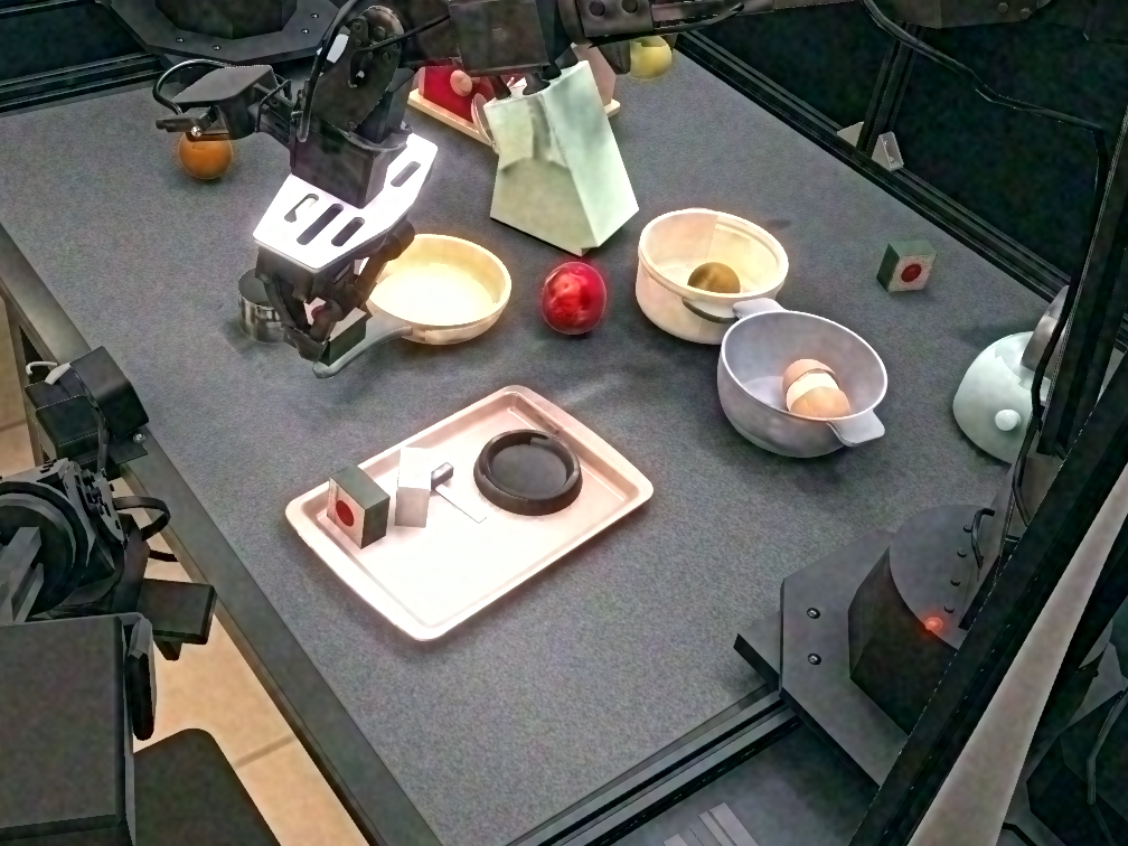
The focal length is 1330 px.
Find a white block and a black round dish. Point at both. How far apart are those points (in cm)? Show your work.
White block: pixel (419, 475), depth ≈ 84.3 cm
Black round dish: pixel (526, 462), depth ≈ 90.9 cm
Offset in the image plane ≈ 7.0 cm
Depth offset = 90.9 - 84.3 = 6.6 cm
Total distance = sqrt(offset in the image plane^2 + depth offset^2) = sqrt(7.0^2 + 6.6^2) = 9.6 cm
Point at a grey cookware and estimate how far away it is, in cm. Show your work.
Location: (767, 356)
Edges: (718, 359), (878, 407)
Apparent span = sqrt((878 - 718)^2 + (407 - 359)^2) = 167 px
Physical span ≈ 11.5 cm
Distance = focal length * physical span / apparent span = 1330 * 11.5 / 167 = 91.6 cm
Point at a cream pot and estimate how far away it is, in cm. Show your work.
Location: (661, 281)
Edges: (639, 259), (776, 295)
Apparent span = sqrt((776 - 639)^2 + (295 - 259)^2) = 142 px
Physical span ≈ 10.8 cm
Distance = focal length * physical span / apparent span = 1330 * 10.8 / 142 = 101.2 cm
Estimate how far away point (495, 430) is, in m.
0.937
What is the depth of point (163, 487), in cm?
87.0
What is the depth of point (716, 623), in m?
0.834
